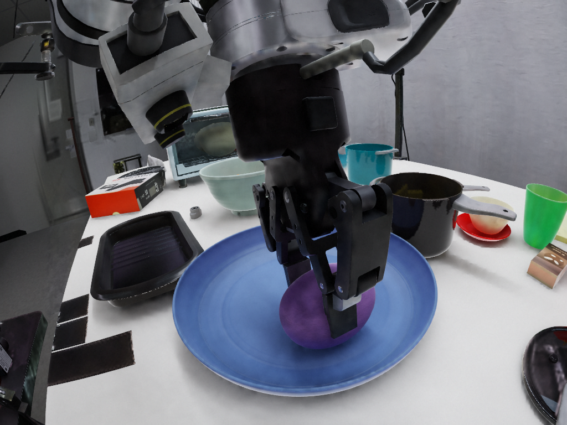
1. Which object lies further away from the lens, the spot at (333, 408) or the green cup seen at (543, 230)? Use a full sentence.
Of the two, the spot at (333, 408) and the green cup seen at (543, 230), the farther is the green cup seen at (543, 230).
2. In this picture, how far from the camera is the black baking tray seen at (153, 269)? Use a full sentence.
Measured from the camera, the black baking tray seen at (153, 269) is 337 mm away.
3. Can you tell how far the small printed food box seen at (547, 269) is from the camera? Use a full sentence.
In camera coordinates, the small printed food box seen at (547, 269) has a depth of 200 mm.
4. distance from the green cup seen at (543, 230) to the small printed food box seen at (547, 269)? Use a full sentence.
The estimated distance from the small printed food box seen at (547, 269) to the green cup seen at (543, 230) is 82 mm.
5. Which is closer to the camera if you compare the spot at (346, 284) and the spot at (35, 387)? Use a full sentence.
Between the spot at (35, 387) and the spot at (346, 284), the nearer to the camera turns out to be the spot at (346, 284).
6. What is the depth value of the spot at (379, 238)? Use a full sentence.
The camera sees the spot at (379, 238) at a depth of 125 mm.
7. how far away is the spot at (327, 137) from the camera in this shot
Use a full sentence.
In this image, the depth of the spot at (327, 137) is roughly 140 mm.
